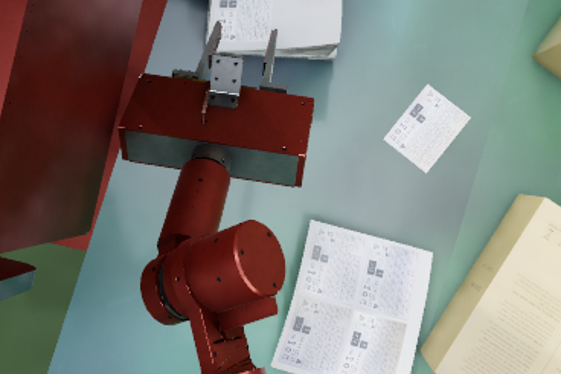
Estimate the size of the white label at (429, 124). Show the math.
Physical size ≈ 8.1 cm
Opposite edges: (405, 155), (449, 100)
Apparent size = sqrt((449 - 405)^2 + (155 - 100)^2) = 70 px
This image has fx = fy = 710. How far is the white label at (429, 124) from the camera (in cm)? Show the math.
Distance = focal length * physical size / apparent size = 710 * 8.1 / 70 = 82.2 cm
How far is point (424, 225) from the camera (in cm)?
81.0
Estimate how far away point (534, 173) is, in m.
0.805
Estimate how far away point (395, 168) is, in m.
0.816
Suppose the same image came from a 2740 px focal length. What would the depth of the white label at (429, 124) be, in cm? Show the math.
Distance = focal length * physical size / apparent size = 2740 * 8.1 / 70 = 317.1 cm
